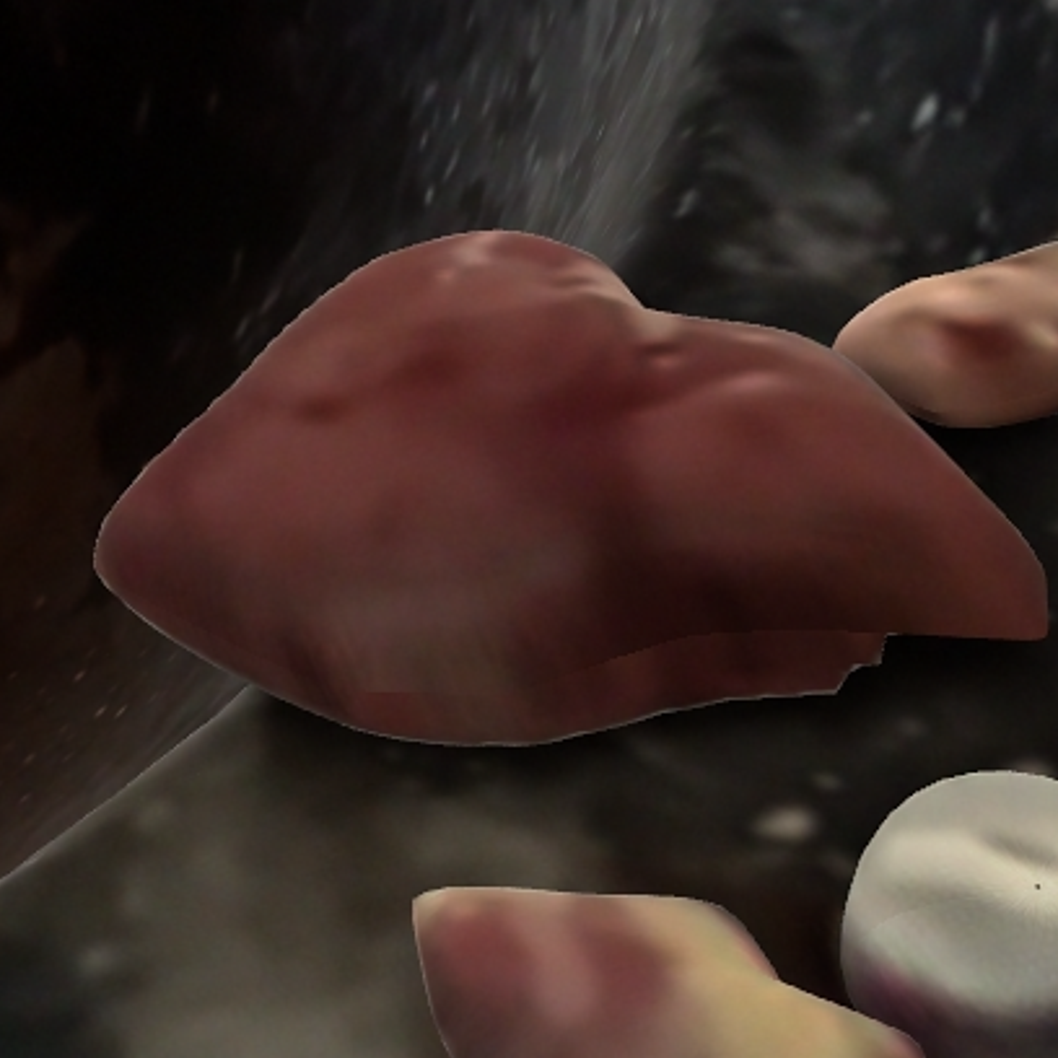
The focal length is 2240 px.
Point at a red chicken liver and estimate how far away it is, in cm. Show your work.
Position in the image: (675, 527)
Endpoints: (93, 558), (909, 418)
Apparent span = √((909 − 93)² + (558 − 418)²) = 828 px
Actual span ≈ 8.0 cm
Depth = focal length × actual span ÷ apparent span = 2240 × 8.0 ÷ 828 = 21.6 cm
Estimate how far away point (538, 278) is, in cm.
23.5
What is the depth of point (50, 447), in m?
0.47
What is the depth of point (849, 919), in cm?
19.2
